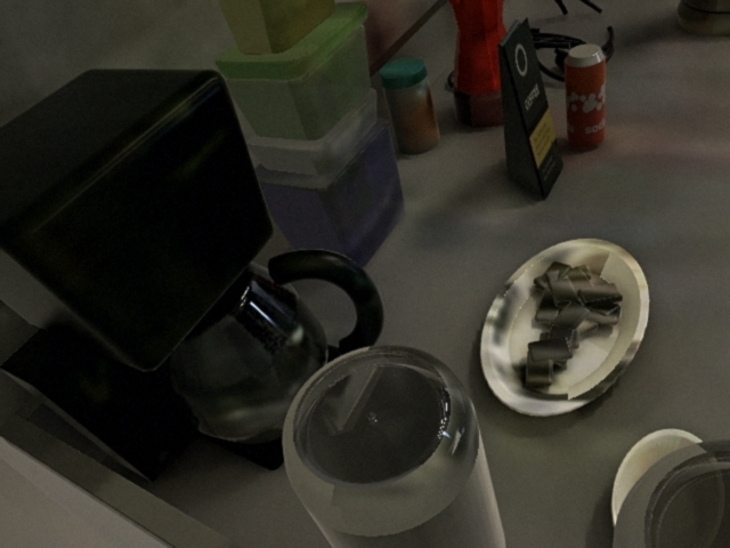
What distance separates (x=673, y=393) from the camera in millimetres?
496

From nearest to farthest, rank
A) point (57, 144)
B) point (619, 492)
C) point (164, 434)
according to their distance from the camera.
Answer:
1. point (57, 144)
2. point (619, 492)
3. point (164, 434)

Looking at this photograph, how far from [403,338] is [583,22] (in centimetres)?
74.1

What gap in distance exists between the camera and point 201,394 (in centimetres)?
47.4

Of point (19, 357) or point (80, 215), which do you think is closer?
point (80, 215)

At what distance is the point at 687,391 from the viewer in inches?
19.45

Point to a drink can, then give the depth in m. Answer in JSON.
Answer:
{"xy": [581, 86], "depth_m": 0.713}

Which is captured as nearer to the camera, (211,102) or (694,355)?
(211,102)

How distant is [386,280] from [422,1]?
538mm

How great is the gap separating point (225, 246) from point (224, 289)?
0.108 ft

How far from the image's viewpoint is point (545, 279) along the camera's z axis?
1.952 ft

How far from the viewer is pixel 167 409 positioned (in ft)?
1.842

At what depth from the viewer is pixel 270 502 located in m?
0.518

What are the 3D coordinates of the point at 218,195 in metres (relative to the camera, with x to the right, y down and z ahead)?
(-0.103, -0.055, 0.420)

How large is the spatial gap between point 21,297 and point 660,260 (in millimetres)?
566

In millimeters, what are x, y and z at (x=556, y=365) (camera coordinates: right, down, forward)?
(171, 82, 537)

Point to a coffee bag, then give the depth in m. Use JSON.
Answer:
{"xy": [534, 117], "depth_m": 0.676}

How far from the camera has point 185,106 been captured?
0.385 meters

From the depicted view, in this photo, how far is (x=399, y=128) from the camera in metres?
0.845

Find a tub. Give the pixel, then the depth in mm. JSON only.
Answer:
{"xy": [300, 91], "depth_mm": 566}
